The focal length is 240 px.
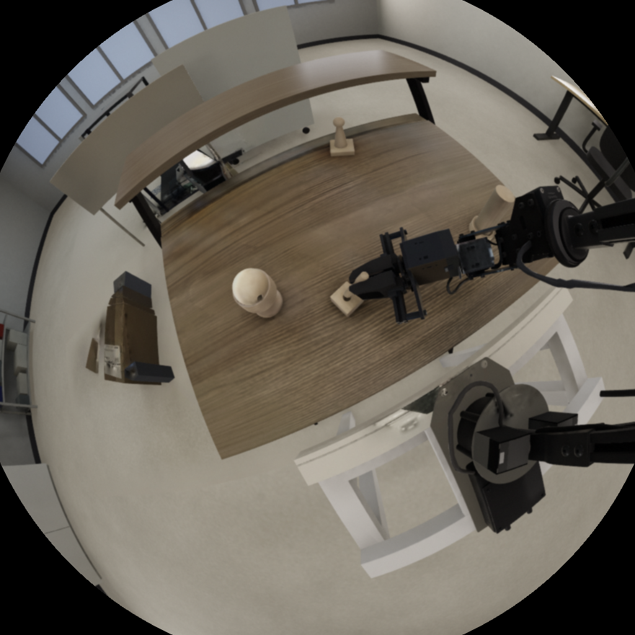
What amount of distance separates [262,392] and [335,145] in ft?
1.40

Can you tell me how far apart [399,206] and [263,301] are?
24.5cm

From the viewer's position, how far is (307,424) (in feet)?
0.88

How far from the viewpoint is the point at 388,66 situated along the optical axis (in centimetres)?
25.9

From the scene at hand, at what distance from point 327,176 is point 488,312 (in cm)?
32.5

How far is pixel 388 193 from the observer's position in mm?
330

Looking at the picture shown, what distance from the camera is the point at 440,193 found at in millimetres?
318

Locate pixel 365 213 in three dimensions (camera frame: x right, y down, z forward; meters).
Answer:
(0.071, -0.153, 0.326)

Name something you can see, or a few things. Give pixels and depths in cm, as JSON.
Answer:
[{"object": "tall wooden cylinder", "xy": [495, 203], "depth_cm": 22.0}, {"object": "wooden ball", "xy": [254, 286], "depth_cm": 24.1}, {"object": "wooden egg cup", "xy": [271, 309], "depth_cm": 30.2}]

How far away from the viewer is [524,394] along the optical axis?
0.564 ft

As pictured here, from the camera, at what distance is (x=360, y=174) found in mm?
348

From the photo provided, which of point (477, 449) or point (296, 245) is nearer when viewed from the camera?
point (477, 449)

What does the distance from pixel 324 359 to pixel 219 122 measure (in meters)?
0.38

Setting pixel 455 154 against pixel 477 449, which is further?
pixel 455 154

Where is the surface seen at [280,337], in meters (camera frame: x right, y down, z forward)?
(-0.046, 0.025, 0.300)

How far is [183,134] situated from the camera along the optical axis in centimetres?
27.1

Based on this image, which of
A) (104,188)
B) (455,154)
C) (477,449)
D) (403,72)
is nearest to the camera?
(477,449)

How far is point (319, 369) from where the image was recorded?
28.3 centimetres
